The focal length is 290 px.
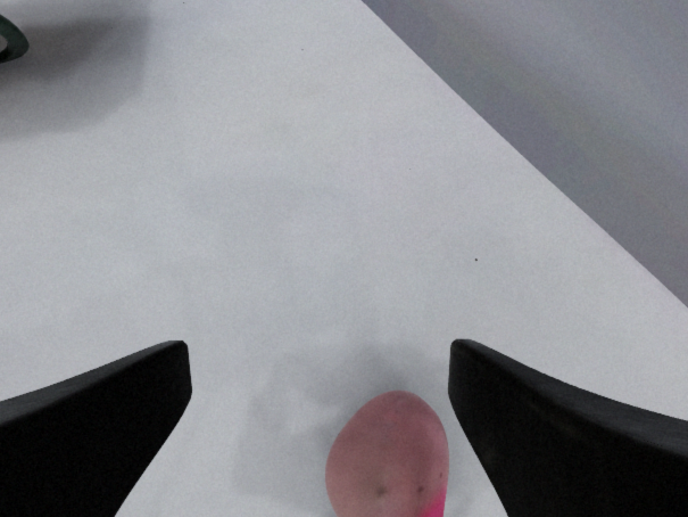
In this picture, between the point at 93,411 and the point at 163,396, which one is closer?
the point at 93,411

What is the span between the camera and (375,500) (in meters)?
0.120

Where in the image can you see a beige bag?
(6, 31)

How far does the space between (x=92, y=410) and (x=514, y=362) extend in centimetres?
9.7

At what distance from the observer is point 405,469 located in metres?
0.122

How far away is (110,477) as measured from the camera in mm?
65

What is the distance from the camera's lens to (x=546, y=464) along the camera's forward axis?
2.18 inches

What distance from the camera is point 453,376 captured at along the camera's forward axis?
0.095 metres

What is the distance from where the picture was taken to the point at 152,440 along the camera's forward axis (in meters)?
0.079

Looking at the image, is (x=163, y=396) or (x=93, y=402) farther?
(x=163, y=396)

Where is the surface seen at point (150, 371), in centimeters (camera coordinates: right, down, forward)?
(-5.1, 3.0, 7.7)

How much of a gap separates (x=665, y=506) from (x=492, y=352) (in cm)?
4.7

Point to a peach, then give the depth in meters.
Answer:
(403, 475), 0.121 meters

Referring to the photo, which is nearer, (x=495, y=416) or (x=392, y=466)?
(x=495, y=416)

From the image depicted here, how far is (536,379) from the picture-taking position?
0.216ft

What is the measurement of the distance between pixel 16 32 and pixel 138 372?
36.3 cm

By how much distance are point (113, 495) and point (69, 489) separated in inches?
0.57

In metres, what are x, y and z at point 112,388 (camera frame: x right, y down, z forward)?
(-0.052, 0.029, 0.065)

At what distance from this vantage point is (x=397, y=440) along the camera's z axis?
128 millimetres
